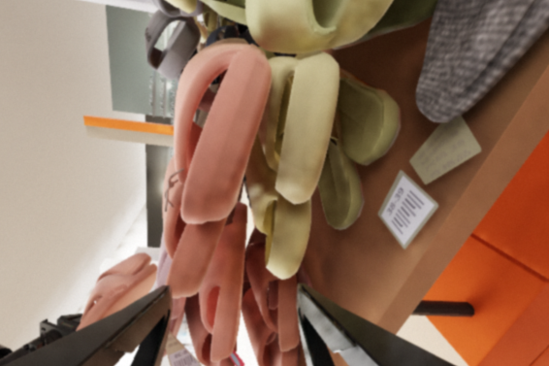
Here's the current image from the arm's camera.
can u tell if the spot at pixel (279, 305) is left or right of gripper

Pretty sure it's right.

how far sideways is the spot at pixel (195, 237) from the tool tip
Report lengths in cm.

Just about 2.6 cm left.

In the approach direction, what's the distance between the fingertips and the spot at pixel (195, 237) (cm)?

Close to 3.2 cm.

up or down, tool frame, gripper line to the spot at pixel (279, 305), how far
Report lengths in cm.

Target offset 12.2 cm down.

